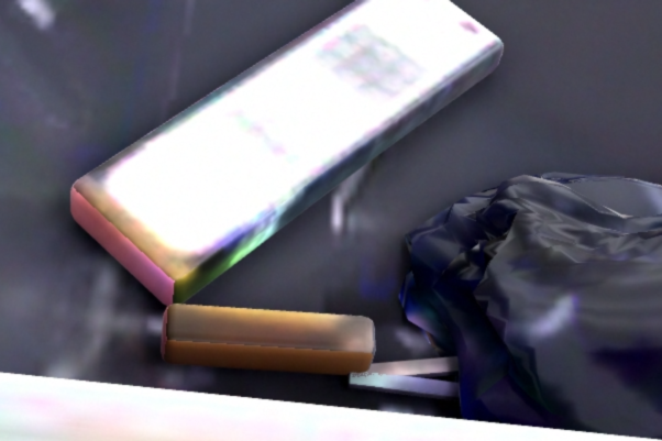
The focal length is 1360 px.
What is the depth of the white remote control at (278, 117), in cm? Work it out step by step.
True size ≈ 5.5 cm
Endpoints: (244, 71), (332, 189)
Apparent size = √((332 − 244)² + (189 − 71)²) = 147 px
Distance from the camera = focal length × true size / apparent size = 1360 × 5.5 / 147 = 50.9 cm
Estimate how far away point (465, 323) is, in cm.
44.5
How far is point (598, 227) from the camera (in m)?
0.478
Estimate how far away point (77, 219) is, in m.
0.460
